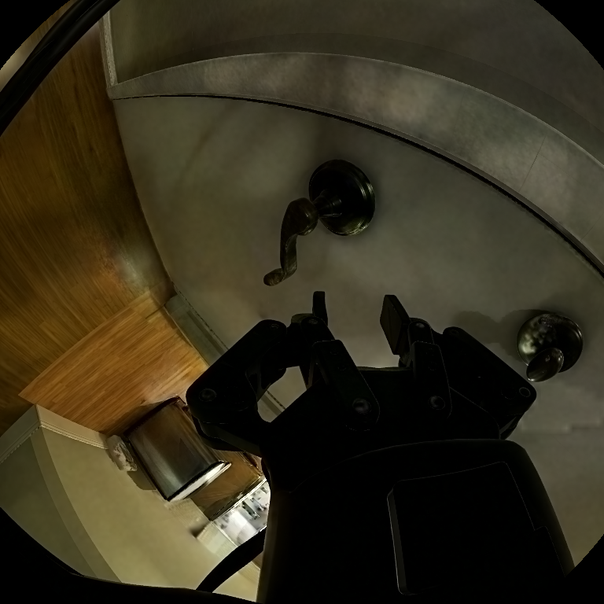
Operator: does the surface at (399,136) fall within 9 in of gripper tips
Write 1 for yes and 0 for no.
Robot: 1
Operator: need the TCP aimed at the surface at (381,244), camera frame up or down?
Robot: Up.
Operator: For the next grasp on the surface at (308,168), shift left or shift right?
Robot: Left.
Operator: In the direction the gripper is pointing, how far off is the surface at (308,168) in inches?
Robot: About 3.5 in.
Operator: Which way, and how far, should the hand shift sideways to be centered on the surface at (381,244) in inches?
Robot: 1.1 in to the right.
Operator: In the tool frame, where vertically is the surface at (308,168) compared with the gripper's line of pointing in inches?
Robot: 3.5 in up.
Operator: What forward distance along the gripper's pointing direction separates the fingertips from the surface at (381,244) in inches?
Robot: About 2.2 in.
